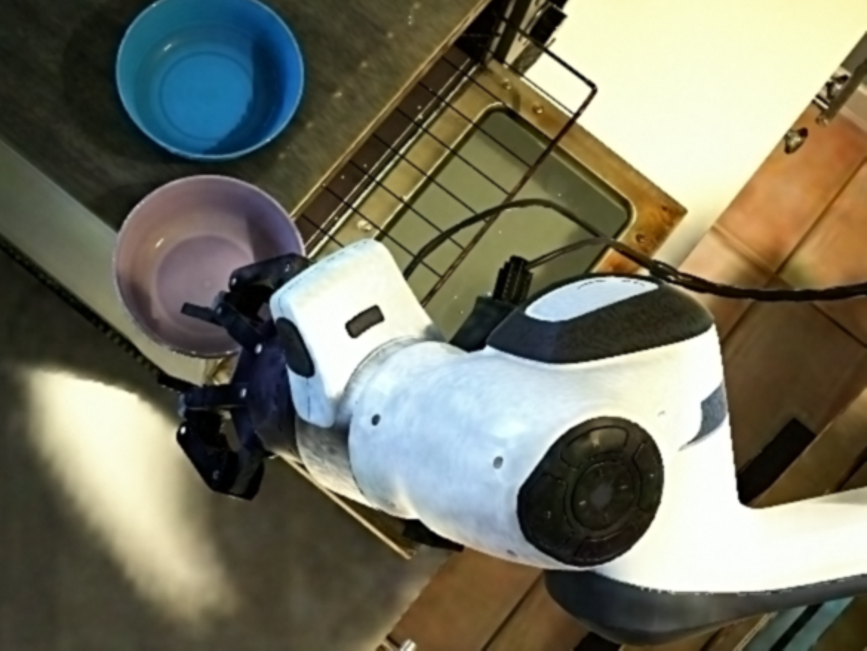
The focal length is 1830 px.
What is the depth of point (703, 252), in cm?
246.4
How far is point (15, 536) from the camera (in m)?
1.337
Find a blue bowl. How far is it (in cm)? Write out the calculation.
Position in the image: (188, 83)
Edges: (145, 9), (274, 137)
Span in pixels = sqrt((274 - 145)**2 + (137 - 9)**2) = 182 px
True span ~ 11.5 cm
Distance from the camera = focal length * true span / span in pixels = 1830 * 11.5 / 182 = 115.6 cm
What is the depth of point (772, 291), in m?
1.070
